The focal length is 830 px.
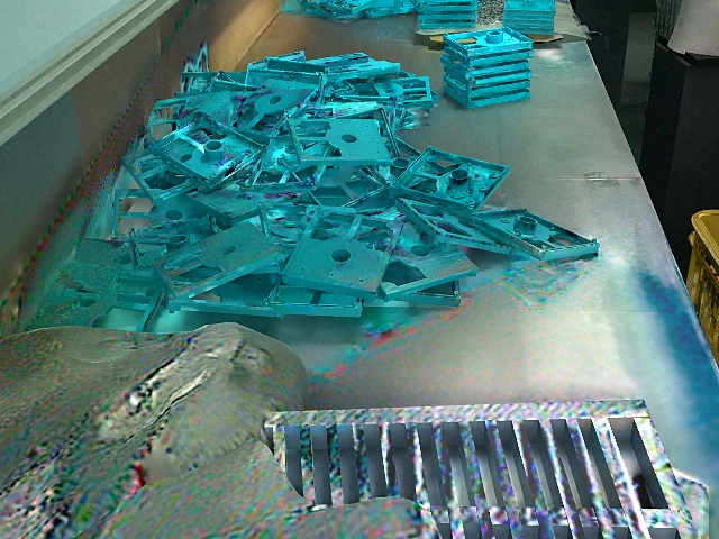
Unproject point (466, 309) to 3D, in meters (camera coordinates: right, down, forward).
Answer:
(0.110, 0.041, 0.855)

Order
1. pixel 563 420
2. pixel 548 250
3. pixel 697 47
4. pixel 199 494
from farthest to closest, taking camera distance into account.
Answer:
pixel 697 47 → pixel 548 250 → pixel 563 420 → pixel 199 494

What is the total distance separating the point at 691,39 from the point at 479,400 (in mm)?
1053

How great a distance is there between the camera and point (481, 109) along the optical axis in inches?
52.98

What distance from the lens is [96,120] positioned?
0.96 meters

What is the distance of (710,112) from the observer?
1.54 metres

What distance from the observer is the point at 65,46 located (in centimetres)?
59.6

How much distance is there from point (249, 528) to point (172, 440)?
0.11 metres

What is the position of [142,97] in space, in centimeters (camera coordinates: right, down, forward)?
(-29.0, -23.0, 111.1)

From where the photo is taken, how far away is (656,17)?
123.23 inches

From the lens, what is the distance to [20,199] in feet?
2.63

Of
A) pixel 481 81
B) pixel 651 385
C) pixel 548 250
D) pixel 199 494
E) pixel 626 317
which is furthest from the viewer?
pixel 481 81

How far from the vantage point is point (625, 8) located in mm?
2054

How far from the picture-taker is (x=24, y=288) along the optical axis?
0.82m

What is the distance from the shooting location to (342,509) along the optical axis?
56.7cm

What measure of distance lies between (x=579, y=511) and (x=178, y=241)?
0.54m

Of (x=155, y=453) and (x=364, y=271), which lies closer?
(x=155, y=453)

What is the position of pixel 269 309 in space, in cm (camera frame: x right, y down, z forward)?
(-8.9, 3.9, 82.0)

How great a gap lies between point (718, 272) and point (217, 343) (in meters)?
0.64

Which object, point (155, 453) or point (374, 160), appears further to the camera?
point (374, 160)

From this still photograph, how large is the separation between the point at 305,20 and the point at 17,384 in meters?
1.35

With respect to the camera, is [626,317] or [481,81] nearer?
[626,317]

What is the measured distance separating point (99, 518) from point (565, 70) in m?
1.19
